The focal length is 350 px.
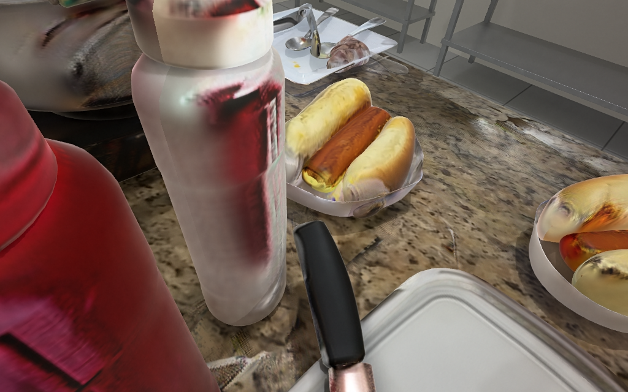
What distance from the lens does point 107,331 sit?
85 mm

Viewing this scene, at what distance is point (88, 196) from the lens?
0.076m

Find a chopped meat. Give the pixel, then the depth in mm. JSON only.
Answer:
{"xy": [352, 49], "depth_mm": 506}

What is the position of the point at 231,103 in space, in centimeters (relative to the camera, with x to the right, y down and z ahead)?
(-2.8, -3.1, 11.7)

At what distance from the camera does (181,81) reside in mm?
112

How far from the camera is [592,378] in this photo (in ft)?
0.587

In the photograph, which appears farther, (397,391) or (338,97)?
(338,97)

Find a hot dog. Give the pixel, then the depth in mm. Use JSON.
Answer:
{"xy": [403, 157], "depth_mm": 299}

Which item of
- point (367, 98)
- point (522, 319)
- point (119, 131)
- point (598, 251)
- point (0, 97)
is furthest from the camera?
point (367, 98)

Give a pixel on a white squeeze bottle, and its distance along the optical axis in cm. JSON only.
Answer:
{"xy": [232, 242], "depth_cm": 16.8}

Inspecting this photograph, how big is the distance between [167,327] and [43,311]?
5.2cm

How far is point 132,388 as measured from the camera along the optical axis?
0.103 m

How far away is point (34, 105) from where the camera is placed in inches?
10.33

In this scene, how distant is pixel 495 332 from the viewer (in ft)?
0.640

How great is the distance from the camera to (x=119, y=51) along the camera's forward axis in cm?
25.1

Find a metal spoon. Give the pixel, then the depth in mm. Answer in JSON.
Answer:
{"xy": [375, 21], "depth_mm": 596}

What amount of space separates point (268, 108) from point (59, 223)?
80 millimetres

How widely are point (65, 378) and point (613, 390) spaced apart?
0.766 ft

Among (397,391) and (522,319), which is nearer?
(397,391)

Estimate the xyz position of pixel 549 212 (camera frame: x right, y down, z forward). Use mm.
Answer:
(181, 12, 265)
